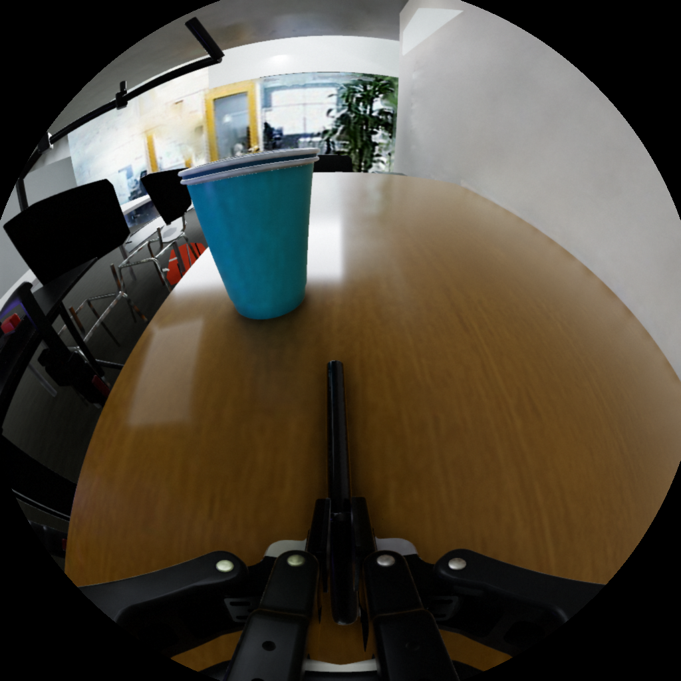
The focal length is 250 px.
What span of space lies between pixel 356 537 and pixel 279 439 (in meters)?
0.073

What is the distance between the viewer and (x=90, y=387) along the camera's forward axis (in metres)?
0.169

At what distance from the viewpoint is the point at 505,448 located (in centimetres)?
11.4

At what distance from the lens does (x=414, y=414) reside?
13.4cm

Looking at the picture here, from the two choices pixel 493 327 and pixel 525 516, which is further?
pixel 493 327

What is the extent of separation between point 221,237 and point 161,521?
168 millimetres

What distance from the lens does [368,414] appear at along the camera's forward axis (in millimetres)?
135

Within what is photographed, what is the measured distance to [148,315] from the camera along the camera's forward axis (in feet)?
4.477

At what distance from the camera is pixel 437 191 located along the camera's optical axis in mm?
646

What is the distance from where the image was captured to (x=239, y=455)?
0.115 metres

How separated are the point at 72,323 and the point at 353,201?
33.59 inches

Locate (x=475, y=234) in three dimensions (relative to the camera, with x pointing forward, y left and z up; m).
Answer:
(0.363, -0.237, 0.186)

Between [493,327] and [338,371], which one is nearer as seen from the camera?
[338,371]

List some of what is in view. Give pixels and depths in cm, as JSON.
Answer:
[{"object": "blue cup", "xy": [259, 220], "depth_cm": 12.9}, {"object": "black pen", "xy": [333, 431], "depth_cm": 11.4}]

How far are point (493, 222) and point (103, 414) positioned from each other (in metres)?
0.700

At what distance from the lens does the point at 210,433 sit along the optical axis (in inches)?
4.80

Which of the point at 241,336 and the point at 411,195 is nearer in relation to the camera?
the point at 241,336

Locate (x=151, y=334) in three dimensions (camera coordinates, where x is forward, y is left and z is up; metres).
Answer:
(0.180, 0.170, 0.006)
